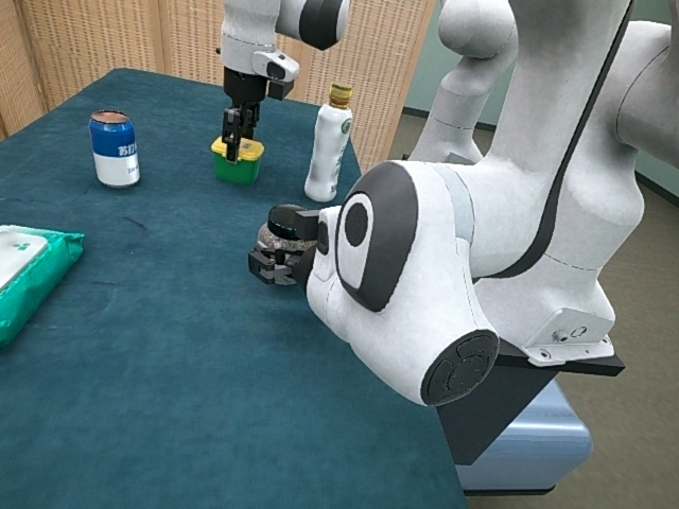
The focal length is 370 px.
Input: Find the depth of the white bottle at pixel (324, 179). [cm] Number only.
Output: 72.4
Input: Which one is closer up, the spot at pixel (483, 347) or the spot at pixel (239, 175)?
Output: spot at pixel (483, 347)
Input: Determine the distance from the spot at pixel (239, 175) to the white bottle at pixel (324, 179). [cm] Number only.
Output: 16.8
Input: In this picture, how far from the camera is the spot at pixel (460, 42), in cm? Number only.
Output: 71.6
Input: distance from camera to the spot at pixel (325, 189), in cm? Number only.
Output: 73.5
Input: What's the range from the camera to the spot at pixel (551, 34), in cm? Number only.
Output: 24.5
